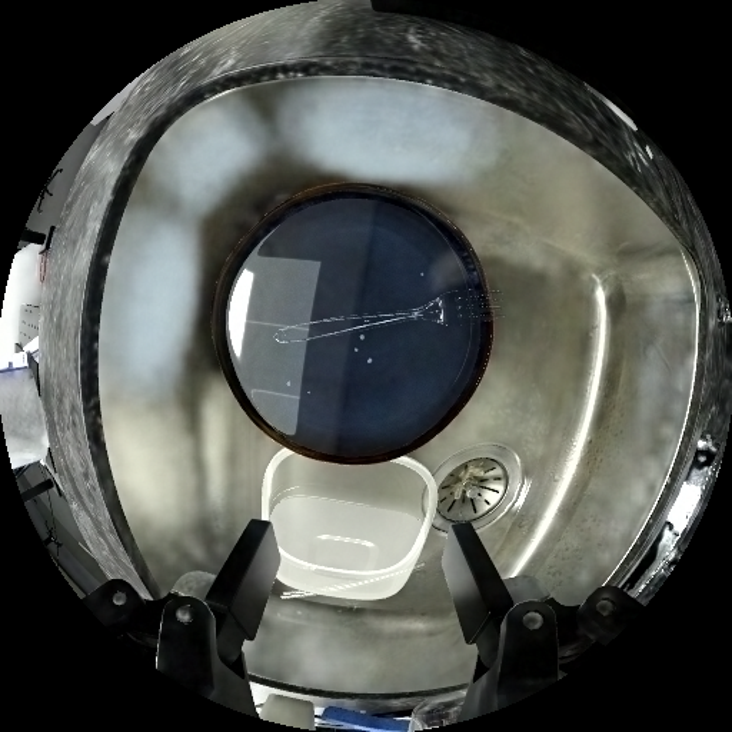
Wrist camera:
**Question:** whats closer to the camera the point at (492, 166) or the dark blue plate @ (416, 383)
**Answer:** The point at (492, 166).

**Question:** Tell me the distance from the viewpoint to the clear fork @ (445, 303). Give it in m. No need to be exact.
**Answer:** Approx. 0.17m.

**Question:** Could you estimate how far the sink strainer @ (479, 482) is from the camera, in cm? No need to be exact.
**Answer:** Approx. 25cm.

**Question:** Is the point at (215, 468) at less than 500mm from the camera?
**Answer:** Yes.

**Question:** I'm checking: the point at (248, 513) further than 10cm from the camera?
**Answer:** Yes.

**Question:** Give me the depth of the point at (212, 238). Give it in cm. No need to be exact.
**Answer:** Approx. 16cm.

